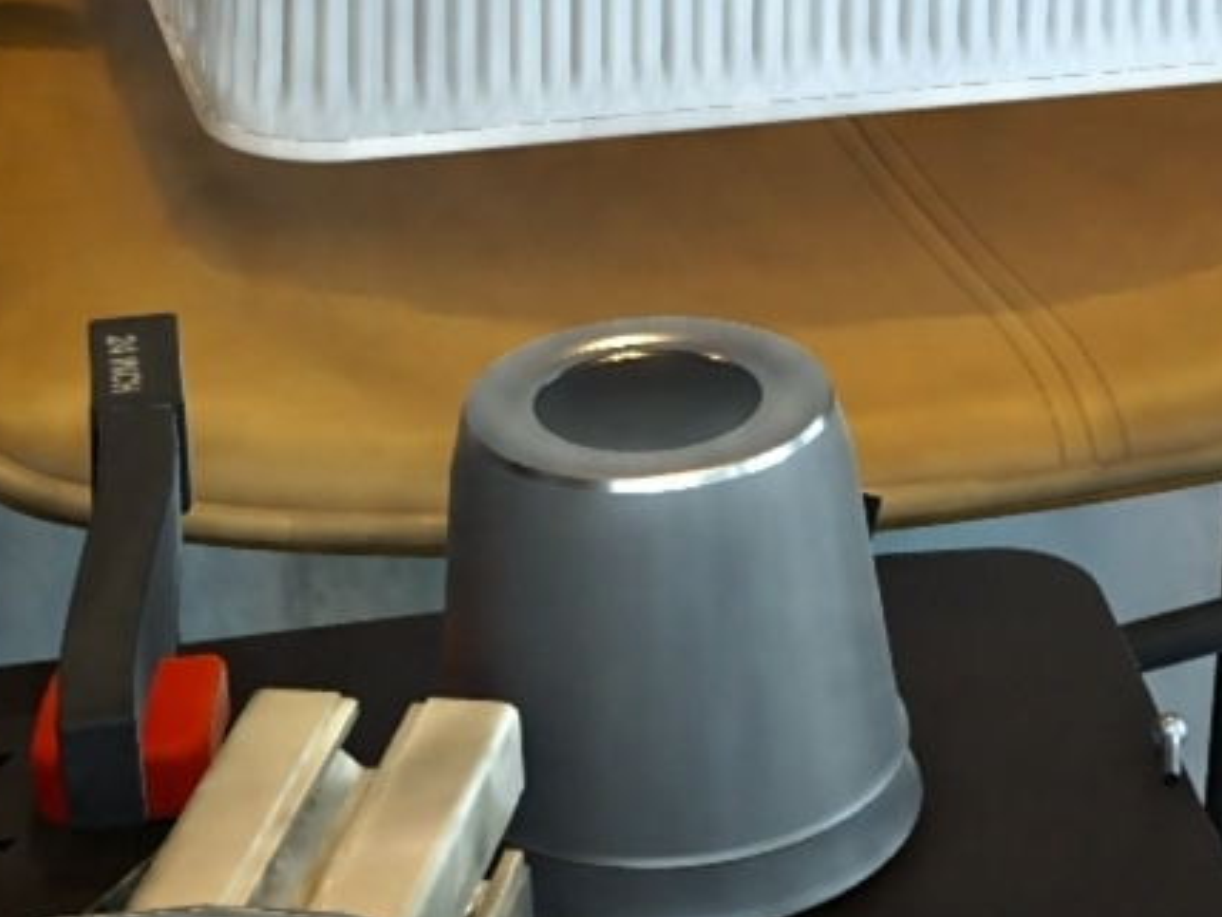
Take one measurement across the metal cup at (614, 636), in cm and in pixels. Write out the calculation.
Real size: about 6.7 cm
Endpoints: (441, 671), (877, 583)
Size in the image = sqrt((877 - 441)^2 + (671 - 583)^2) = 445 px
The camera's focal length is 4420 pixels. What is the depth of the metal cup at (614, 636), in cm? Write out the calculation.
Distance = focal length * real size / size in the image = 4420 * 6.7 / 445 = 66.5 cm
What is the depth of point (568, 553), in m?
0.642
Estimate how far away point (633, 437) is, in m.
0.657
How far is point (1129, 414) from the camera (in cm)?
89.0
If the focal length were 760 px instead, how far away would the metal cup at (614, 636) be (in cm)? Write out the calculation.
Distance = focal length * real size / size in the image = 760 * 6.7 / 445 = 11.4 cm
